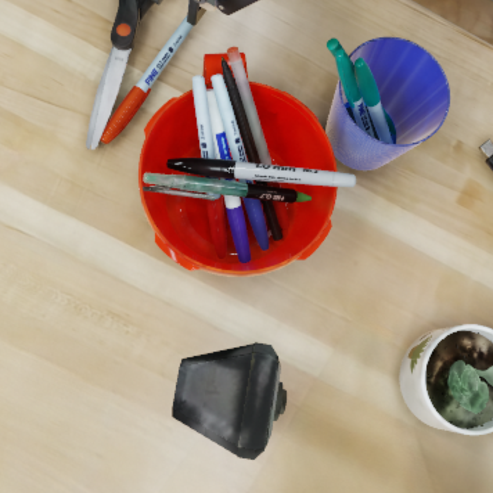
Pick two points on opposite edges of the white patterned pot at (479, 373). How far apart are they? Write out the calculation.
True size ≈ 7.8 cm
Edge pixels: (461, 325), (461, 433)
Size in pixels = 433 - 325 = 108 px
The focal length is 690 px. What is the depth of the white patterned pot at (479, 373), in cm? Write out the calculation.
Depth = focal length · true size / size in pixels = 690 · 7.8 / 108 = 49.8 cm
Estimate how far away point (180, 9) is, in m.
0.574
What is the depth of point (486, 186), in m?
0.597
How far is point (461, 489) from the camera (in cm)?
55.3
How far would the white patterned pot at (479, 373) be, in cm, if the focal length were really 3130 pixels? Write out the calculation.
Depth = focal length · true size / size in pixels = 3130 · 7.8 / 108 = 226.1 cm
